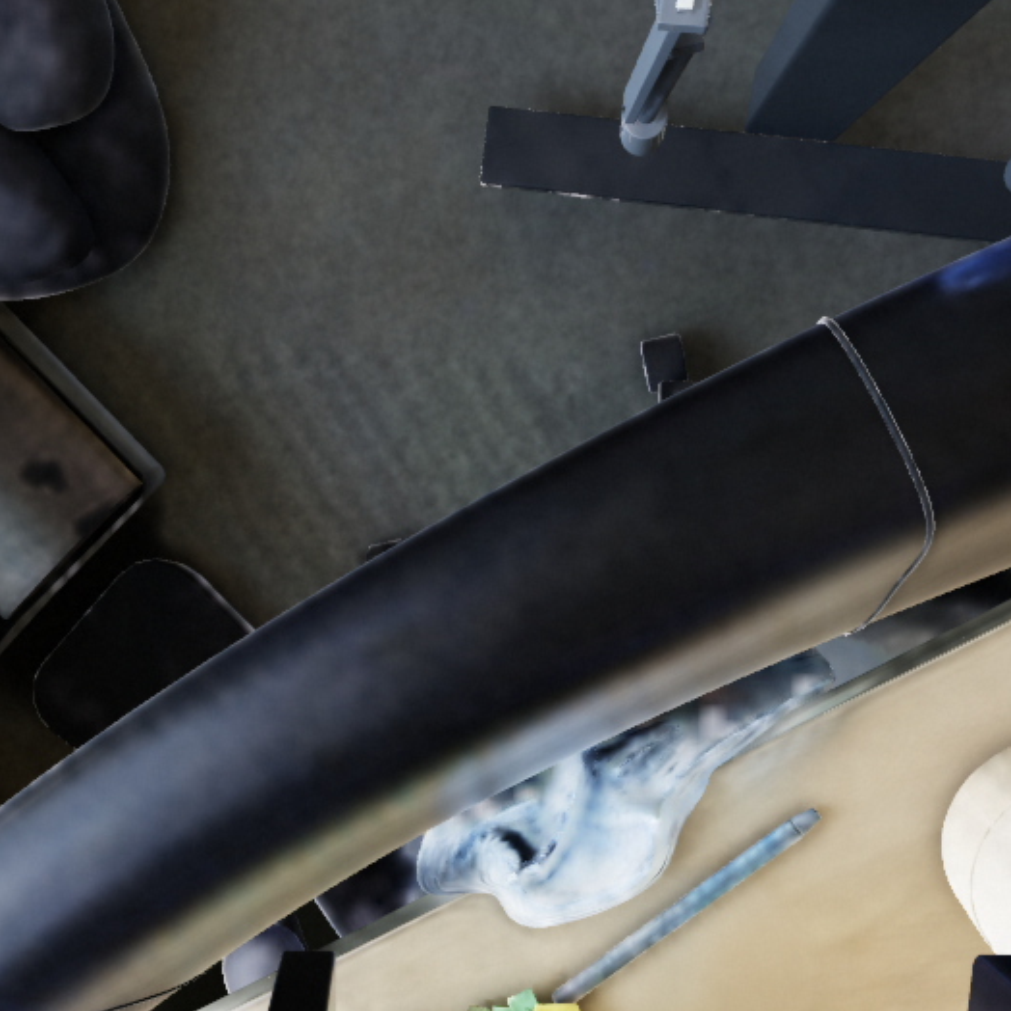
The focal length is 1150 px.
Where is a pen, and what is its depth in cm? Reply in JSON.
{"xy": [687, 907], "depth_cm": 49.9}
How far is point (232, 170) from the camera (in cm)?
117.0
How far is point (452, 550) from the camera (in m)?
0.325
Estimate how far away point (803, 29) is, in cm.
73.5
